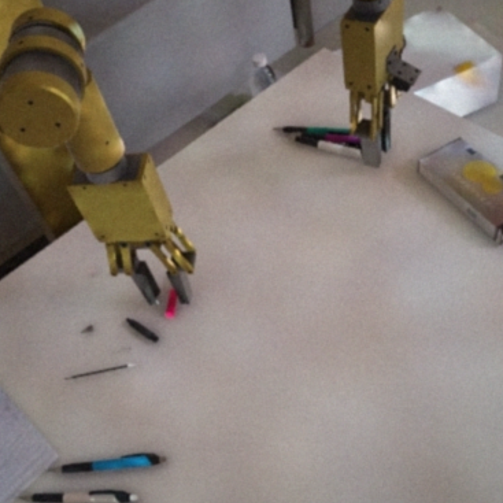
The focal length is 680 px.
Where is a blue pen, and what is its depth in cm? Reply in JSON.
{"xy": [136, 458], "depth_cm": 74.4}
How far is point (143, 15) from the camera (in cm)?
129.7
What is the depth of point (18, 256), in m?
1.55
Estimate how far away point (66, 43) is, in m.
0.53
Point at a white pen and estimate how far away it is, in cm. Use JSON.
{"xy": [89, 498], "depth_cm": 72.9}
